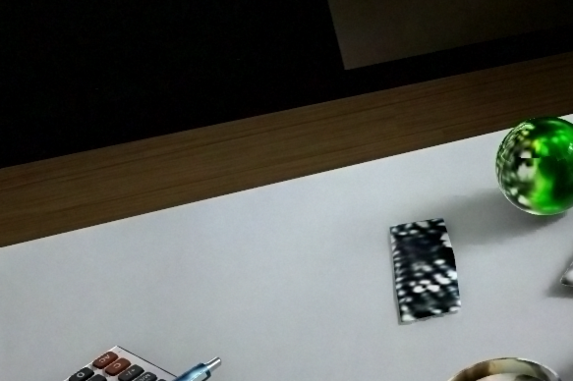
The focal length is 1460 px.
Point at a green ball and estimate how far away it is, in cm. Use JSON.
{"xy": [531, 176], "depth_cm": 91.2}
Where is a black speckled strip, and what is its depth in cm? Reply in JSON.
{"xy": [424, 295], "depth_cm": 89.0}
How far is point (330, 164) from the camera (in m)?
2.62
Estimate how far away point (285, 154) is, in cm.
268.7
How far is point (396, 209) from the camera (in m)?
0.99
